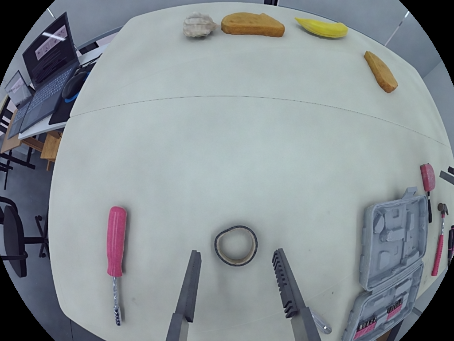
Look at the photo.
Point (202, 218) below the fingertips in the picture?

no

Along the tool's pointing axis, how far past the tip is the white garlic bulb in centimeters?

20.0

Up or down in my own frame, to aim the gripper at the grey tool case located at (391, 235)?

down

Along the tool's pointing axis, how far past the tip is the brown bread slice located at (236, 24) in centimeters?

21.9

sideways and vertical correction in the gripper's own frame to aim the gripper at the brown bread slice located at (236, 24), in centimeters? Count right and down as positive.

0.9, -28.4

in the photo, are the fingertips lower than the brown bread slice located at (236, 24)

yes

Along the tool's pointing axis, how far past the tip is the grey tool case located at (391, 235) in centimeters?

1.1

